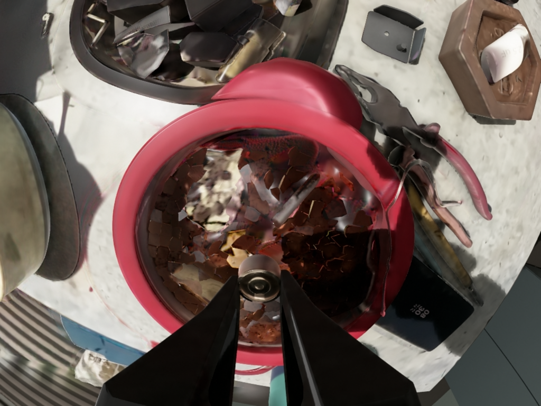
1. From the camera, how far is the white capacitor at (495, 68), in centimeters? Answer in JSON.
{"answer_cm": 12.6}
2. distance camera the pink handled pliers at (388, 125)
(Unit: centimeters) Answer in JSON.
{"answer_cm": 17.3}
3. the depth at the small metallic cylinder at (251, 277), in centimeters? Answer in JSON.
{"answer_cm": 10.6}
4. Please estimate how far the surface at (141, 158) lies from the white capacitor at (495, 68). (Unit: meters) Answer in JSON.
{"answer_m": 0.244}
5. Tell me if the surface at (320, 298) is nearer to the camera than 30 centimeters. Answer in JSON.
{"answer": true}
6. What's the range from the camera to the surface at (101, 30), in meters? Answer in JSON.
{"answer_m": 0.131}
